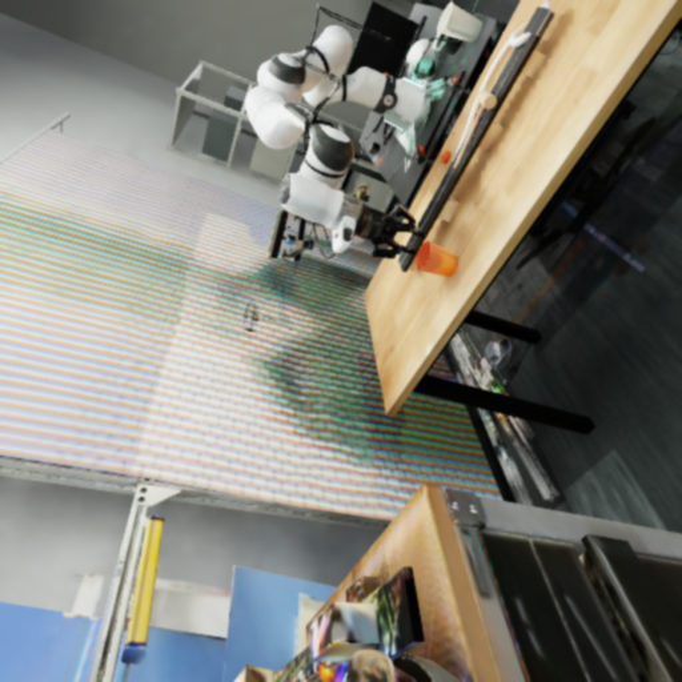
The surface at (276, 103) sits 1195 millimeters from the camera.
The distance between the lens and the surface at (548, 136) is 971 millimeters.
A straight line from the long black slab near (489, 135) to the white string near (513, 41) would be 194 millimeters long.
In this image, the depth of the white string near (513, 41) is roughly 1057 millimeters.
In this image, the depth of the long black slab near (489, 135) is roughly 1149 millimeters.
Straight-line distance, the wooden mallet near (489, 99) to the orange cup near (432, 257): 378 millimeters.
